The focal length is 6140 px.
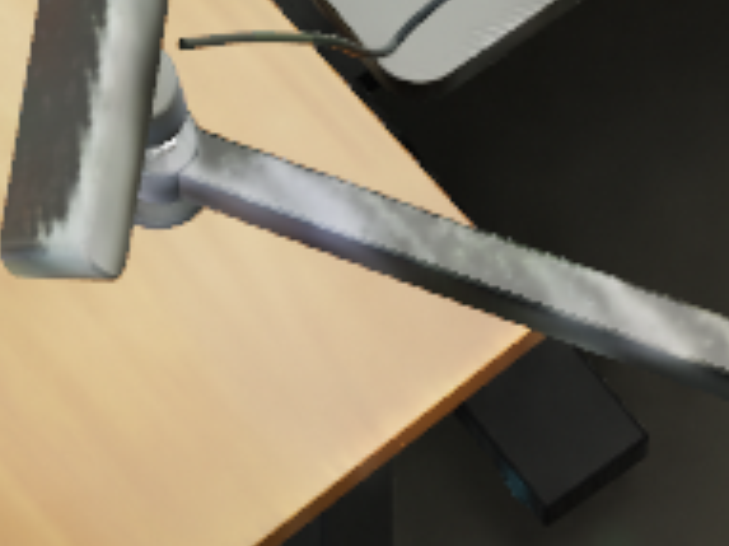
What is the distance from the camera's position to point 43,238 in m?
2.165

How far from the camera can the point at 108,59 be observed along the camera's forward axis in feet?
7.138

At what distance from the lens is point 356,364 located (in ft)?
8.345

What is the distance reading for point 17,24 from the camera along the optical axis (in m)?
2.606

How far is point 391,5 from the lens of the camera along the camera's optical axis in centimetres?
264.2

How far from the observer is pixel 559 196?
3393 millimetres

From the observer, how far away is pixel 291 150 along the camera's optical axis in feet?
8.471

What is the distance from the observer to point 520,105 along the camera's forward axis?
3415mm

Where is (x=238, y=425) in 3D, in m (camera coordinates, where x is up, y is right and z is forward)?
(-0.063, -0.052, 2.533)

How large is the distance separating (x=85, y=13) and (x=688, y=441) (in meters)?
1.194

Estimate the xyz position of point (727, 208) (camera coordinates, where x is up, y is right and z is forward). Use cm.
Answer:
(3.6, 20.0, 339.0)

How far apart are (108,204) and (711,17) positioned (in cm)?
130.3

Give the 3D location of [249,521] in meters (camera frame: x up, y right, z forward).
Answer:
(-0.102, -0.047, 2.517)

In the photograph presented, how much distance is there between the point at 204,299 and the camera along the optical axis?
2.555m
